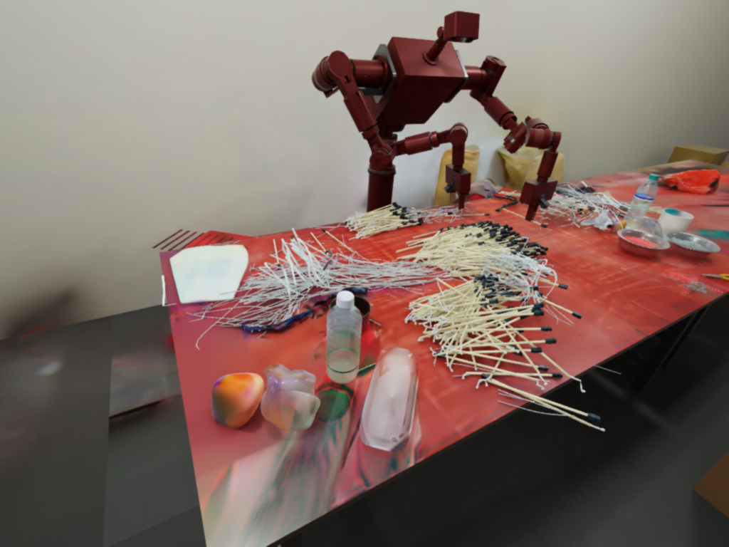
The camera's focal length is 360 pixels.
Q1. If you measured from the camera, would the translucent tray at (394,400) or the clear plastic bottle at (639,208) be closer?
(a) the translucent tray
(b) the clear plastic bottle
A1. a

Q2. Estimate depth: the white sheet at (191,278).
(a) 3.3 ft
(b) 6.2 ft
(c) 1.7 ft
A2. a

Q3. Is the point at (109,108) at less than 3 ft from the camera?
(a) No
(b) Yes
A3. a

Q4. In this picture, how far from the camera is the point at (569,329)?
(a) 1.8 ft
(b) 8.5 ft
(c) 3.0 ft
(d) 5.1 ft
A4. c

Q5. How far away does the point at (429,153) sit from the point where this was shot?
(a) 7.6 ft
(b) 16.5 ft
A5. a

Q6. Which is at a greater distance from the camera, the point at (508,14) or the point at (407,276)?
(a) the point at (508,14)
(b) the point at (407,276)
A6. a

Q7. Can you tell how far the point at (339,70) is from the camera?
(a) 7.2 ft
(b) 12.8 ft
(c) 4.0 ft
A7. c

